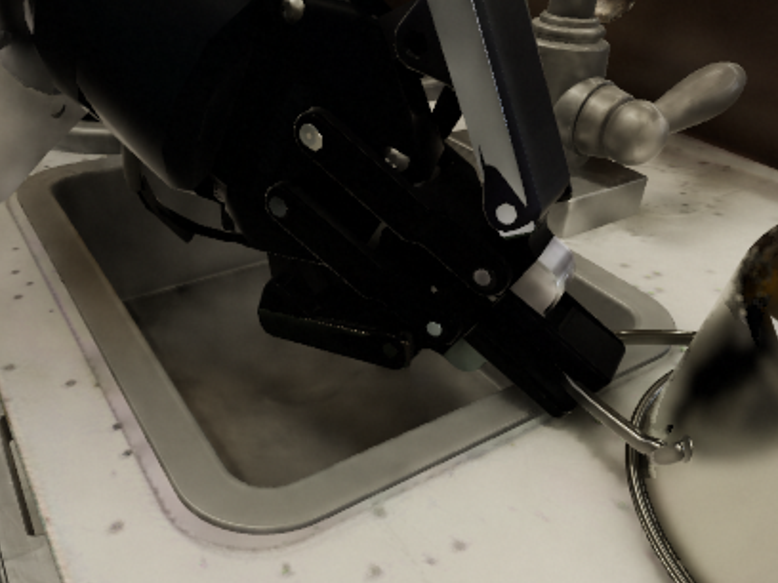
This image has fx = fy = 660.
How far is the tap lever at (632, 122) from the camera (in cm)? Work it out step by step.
Physical size ≈ 7.1 cm
Endpoints: (573, 135), (734, 102)
Size in pixels = √((734 − 573)² + (135 − 102)²) = 164 px
Distance from the camera = focal length × physical size / size in pixels = 660 × 7.1 / 164 = 28.6 cm
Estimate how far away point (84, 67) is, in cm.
17.1
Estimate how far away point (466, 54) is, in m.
0.144
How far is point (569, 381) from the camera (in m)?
0.181
